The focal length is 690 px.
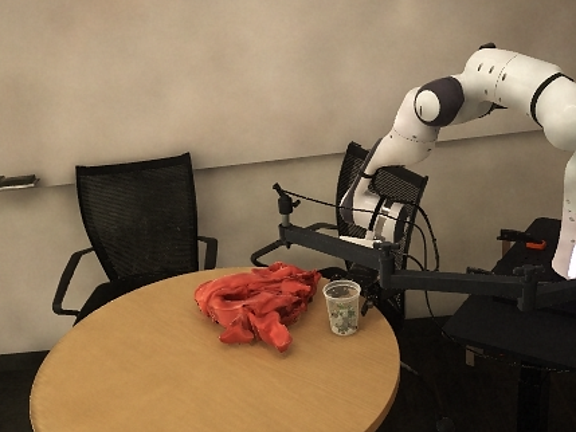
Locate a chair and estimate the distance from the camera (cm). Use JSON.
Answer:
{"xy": [136, 238], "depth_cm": 260.7}

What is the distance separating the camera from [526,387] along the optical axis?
1.65 m

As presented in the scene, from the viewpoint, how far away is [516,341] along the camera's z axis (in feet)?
4.45

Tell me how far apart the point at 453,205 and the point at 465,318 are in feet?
4.23

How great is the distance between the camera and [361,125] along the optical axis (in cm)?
252.0

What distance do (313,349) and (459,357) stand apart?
1.26 meters

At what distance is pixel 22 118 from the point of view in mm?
2500

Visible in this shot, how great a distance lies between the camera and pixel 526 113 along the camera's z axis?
4.717 ft

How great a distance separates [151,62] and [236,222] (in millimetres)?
695

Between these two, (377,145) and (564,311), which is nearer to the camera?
(564,311)

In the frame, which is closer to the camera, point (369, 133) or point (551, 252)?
point (551, 252)

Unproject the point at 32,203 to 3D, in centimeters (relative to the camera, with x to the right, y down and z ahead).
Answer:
(-100.8, -5.1, 267.1)

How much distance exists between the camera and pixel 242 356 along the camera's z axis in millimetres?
1703

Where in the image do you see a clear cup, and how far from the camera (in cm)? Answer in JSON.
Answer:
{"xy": [336, 291], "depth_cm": 177.4}

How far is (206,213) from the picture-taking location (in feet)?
8.84

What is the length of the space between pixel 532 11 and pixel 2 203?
6.745ft

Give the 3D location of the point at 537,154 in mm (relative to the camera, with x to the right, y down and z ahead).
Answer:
(903, -221, 2597)

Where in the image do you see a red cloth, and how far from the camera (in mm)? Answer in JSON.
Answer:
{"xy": [277, 293], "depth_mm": 1829}

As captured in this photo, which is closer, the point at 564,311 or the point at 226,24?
the point at 564,311

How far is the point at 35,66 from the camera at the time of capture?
241.9cm
